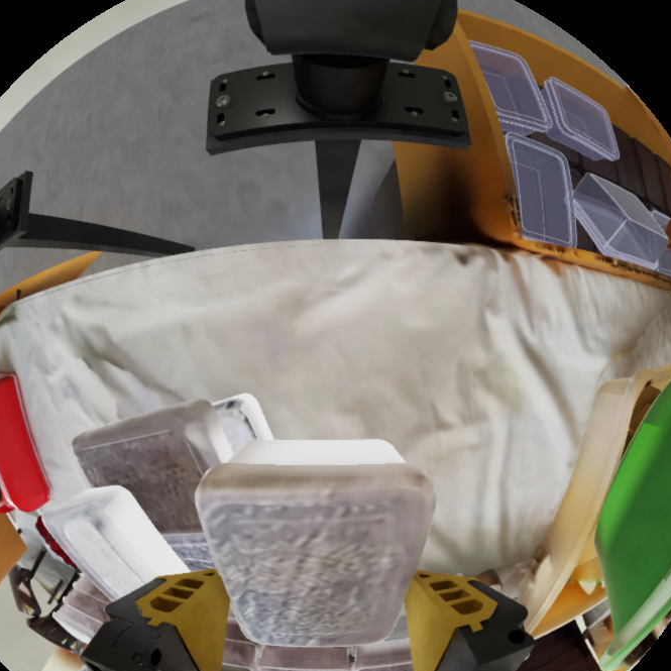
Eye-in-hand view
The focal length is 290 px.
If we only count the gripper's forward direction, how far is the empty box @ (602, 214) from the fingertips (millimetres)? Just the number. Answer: 72
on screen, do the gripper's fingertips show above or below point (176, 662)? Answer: above
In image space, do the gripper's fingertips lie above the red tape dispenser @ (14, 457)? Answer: no
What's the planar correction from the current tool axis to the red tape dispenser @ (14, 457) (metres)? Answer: left: 0.42, down: 0.02
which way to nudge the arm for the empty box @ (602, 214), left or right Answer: right
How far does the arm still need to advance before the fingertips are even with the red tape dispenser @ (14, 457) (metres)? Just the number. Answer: 0.12
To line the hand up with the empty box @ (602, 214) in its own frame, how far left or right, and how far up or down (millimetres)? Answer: right: 302, up: 270
